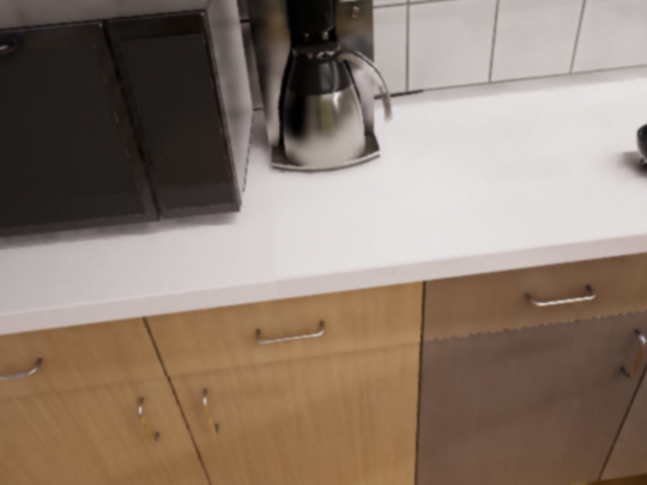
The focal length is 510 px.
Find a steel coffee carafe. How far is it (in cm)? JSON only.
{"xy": [332, 110], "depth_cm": 88.6}
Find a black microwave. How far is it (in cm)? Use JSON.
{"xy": [114, 62], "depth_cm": 67.2}
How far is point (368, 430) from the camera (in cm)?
99.2
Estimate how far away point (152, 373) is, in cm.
83.1
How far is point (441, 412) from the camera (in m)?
0.982
